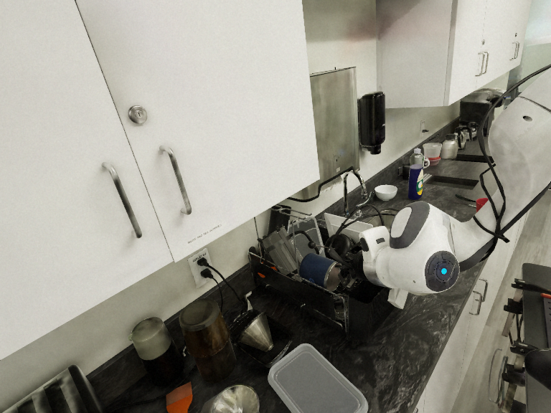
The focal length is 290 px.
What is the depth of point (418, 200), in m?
1.483
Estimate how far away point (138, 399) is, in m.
0.749
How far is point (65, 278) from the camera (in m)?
0.364
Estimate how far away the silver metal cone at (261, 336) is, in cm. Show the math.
Actual size ≈ 9.7 cm
Edge pixels: (248, 324), (272, 347)
Size in the image = √((272 - 248)² + (347 - 324)²) = 33 px
Depth = focal length · actual size / size in the image = 290 · 9.7 / 33 = 85.2 cm
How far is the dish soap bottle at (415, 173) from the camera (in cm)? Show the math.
Actual size ≈ 24.1 cm
Edge pixels: (415, 199), (416, 153)
Size in the image = √((416 - 415)² + (199 - 153)²) = 46 px
Depth = focal length · actual size / size in the image = 290 · 24.1 / 46 = 151.9 cm
